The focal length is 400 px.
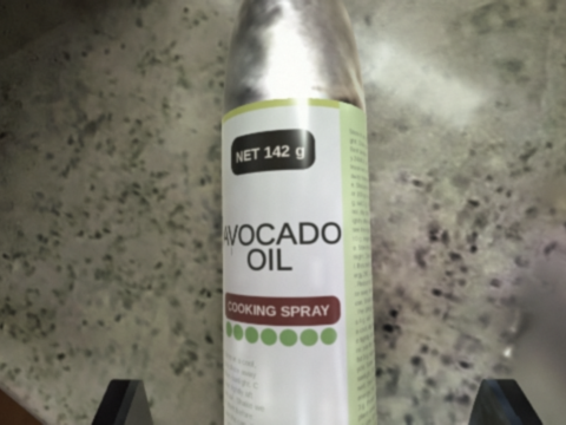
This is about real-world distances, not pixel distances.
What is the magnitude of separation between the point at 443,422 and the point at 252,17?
0.164 meters

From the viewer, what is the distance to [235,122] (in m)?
0.131

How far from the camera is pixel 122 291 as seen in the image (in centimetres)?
18.2

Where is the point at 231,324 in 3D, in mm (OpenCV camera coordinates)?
(-16, 35, 128)

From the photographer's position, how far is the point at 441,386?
0.158 m

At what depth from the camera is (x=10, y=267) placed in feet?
0.631

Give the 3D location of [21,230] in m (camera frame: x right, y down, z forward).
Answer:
(-0.125, 0.009, 0.193)

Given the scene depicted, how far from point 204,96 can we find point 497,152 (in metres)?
0.125

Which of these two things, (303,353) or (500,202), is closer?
(303,353)

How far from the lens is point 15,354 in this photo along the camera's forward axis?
0.619ft

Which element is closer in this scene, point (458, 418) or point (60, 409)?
point (458, 418)

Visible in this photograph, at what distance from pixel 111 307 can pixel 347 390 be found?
116 mm

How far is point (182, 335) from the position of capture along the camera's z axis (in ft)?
0.579

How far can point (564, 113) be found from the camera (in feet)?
0.519

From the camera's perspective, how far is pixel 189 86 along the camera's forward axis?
184 mm

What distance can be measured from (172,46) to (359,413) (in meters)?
0.169

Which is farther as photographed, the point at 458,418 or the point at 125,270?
the point at 125,270

